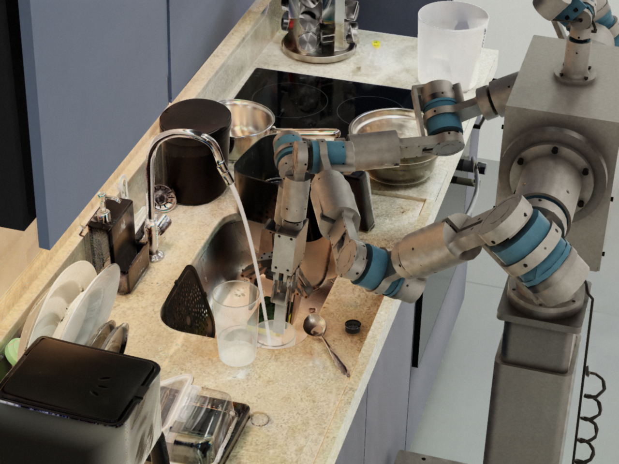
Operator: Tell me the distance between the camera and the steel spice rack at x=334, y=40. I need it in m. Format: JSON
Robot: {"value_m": 3.55}
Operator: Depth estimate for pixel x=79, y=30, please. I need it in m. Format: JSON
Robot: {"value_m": 1.77}
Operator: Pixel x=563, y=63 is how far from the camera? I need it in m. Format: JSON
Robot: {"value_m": 2.33}
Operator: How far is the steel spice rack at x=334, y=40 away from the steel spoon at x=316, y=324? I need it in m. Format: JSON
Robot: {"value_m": 1.10}
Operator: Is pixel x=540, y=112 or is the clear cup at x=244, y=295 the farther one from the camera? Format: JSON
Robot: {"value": "clear cup at x=244, y=295"}
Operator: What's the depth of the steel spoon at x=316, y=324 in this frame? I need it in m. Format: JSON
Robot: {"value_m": 2.66}
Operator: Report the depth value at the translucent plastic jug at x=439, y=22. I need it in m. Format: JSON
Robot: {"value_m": 3.49}
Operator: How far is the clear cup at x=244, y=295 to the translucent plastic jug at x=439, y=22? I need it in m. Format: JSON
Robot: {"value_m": 1.20}
